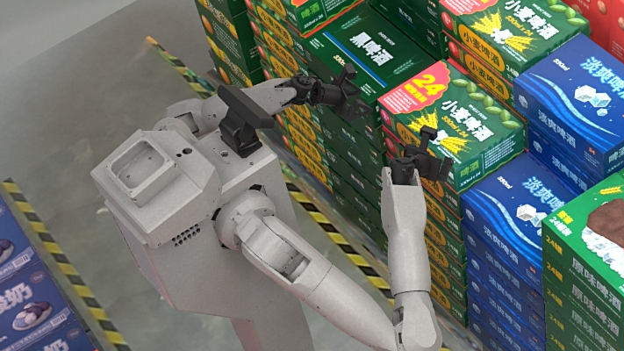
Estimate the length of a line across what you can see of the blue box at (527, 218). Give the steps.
Physical span: about 29.2 cm
Edge pixels: (496, 251), (561, 184)
Span in pixels = sqrt((561 - 496)^2 + (251 - 184)^2) = 93 px
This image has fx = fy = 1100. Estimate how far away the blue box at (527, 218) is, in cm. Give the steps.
Depth = focal length * physical span / span in pixels = 1100 * 29.2 / 93 = 345.4 cm
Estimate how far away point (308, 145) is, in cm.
435.2
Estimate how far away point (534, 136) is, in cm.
342.0
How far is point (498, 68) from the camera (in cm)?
335.5
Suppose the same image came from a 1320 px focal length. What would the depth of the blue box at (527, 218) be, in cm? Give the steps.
Depth = focal length * physical span / span in pixels = 1320 * 29.2 / 93 = 414.5 cm
